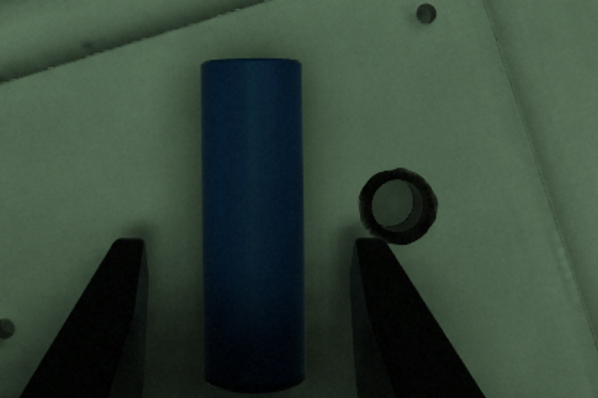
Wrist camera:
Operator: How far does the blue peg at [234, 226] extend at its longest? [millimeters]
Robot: Somewhere around 49 millimeters.
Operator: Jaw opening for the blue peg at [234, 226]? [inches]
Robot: I'd say 0.6 inches.
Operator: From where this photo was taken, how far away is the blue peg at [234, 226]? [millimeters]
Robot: Depth: 134 millimeters.
